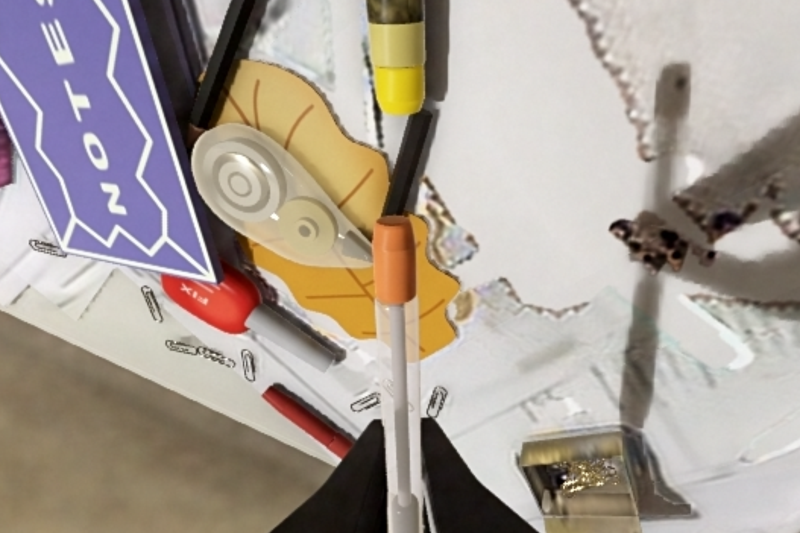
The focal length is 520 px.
> Determine the displacement, expressed in the gripper frame, that brings the fingertips to the short black pencil located at (x=407, y=160). Use centimeters. Format: JSON Use signs: + is right and down and forward.
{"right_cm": 0.3, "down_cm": -4.5, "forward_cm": 9.3}
> Is the translucent correction tape at a distance of less than 6 cm from the tips of the gripper fingers? Format: JSON
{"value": false}
> Along the approach axis only, how far from the fingertips to the purple notebook in centimeters? Format: JSON
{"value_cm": 12.0}
> Need to align with the purple notebook: what's my horizontal and vertical correction in centimeters? Format: JSON Positive means right and down.
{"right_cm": -11.0, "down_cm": -7.7}
